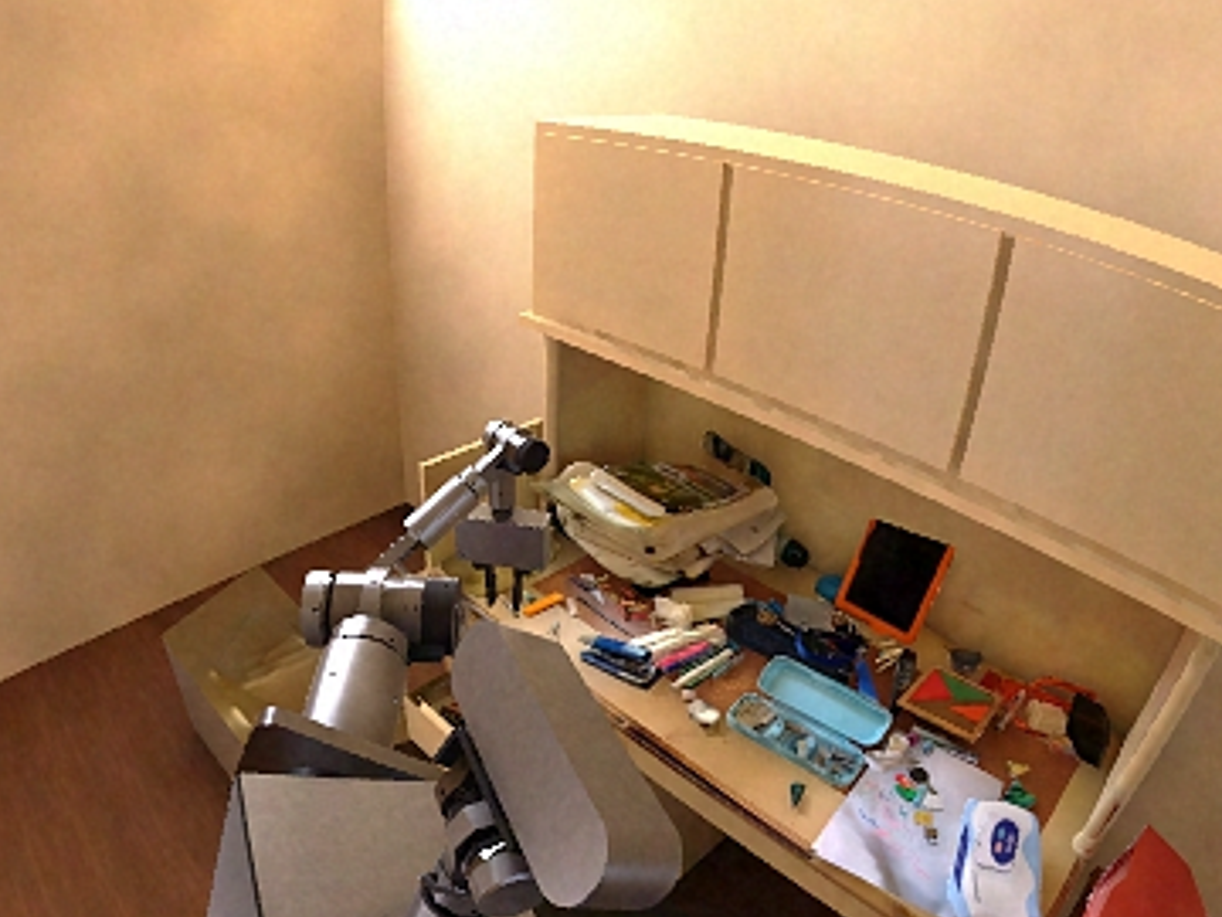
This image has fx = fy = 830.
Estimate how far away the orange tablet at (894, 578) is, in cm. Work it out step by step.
Physical span ≈ 18.7 cm
Edge pixels: (872, 628), (914, 533)
Apparent span = √((914 − 872)² + (628 − 533)²) = 104 px
Depth = focal length × physical span / apparent span = 830 × 18.7 / 104 = 149.2 cm
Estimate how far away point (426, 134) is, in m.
2.28
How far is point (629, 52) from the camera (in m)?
1.66
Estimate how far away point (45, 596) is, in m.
2.23
